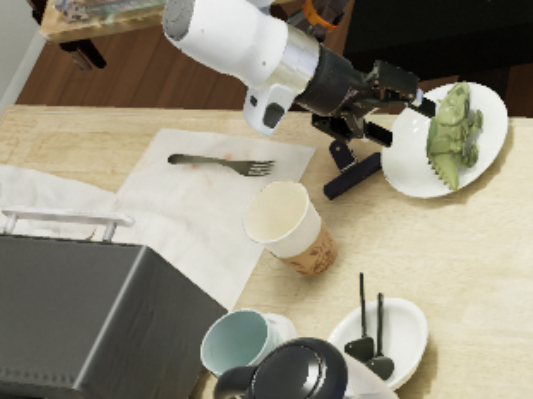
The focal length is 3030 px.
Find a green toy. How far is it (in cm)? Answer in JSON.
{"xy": [451, 148], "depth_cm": 369.7}
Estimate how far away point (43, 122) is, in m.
4.11
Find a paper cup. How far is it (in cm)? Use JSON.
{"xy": [292, 213], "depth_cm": 372.5}
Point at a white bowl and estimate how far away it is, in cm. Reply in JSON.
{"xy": [403, 334], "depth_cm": 359.4}
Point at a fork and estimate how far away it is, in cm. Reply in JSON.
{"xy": [184, 160], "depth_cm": 393.7}
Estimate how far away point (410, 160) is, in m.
3.77
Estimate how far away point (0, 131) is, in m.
4.13
